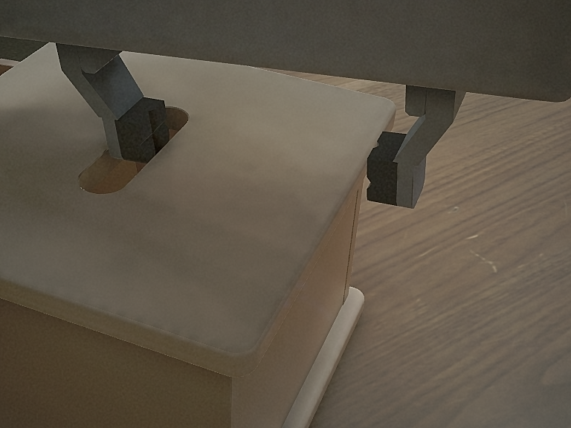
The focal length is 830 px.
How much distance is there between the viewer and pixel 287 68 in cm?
23.1

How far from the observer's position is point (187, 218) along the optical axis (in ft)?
0.850

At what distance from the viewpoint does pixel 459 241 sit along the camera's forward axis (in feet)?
1.431

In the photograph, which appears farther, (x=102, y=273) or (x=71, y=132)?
(x=71, y=132)

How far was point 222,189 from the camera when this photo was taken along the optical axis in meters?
0.273

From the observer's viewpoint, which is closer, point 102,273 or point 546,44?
point 546,44

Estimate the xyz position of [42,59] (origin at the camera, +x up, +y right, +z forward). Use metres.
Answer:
(0.063, -0.100, 0.338)

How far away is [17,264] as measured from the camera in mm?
238

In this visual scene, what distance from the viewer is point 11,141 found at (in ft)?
0.946

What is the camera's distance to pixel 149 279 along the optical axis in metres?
0.236

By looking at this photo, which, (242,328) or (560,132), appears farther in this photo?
(560,132)

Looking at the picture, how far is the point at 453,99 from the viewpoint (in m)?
0.225

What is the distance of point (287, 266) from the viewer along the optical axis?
243 mm

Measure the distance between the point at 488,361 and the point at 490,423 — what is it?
1.38 inches

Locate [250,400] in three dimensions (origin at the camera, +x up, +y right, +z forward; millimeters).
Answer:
(-60, -11, 264)

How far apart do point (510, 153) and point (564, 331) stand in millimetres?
152

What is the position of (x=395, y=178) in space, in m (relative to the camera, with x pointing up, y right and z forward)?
(0.011, 0.033, 0.248)

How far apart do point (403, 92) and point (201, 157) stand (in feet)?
0.992

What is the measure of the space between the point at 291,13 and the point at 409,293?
212 mm

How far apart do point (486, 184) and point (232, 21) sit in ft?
0.938

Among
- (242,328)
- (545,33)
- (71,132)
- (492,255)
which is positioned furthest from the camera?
(492,255)

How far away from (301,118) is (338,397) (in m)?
0.121

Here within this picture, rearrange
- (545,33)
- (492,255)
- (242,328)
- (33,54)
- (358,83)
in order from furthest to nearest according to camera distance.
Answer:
(358,83)
(492,255)
(33,54)
(242,328)
(545,33)
